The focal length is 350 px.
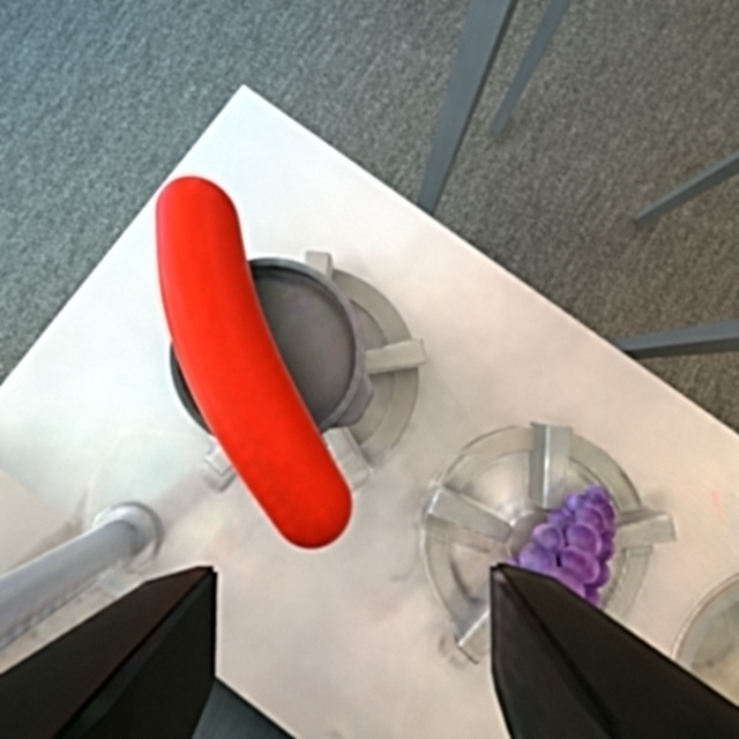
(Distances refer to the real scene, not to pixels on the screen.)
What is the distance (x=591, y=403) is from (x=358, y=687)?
0.21 meters

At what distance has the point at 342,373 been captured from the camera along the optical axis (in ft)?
0.38

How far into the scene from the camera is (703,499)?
209 mm

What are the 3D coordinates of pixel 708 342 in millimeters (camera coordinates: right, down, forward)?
(368, -29, 380)

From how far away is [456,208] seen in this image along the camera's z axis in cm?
73.6

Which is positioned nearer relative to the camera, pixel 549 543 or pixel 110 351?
pixel 549 543

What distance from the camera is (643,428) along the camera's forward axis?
0.693 ft

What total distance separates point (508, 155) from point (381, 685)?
887 mm

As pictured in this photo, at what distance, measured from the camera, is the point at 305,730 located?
0.20 meters

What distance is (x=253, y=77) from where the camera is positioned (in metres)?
0.75

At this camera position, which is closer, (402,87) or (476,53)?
(476,53)

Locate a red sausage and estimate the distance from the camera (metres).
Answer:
(225, 330), 0.087 metres

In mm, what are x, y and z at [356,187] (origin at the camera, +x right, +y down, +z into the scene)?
(-8, -114, 219)

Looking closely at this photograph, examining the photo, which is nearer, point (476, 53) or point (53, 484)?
point (53, 484)

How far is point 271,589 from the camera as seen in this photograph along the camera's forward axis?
0.665ft

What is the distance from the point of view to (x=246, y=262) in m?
0.10

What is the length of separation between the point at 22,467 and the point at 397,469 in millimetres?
221

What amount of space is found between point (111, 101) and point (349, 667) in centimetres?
106.3
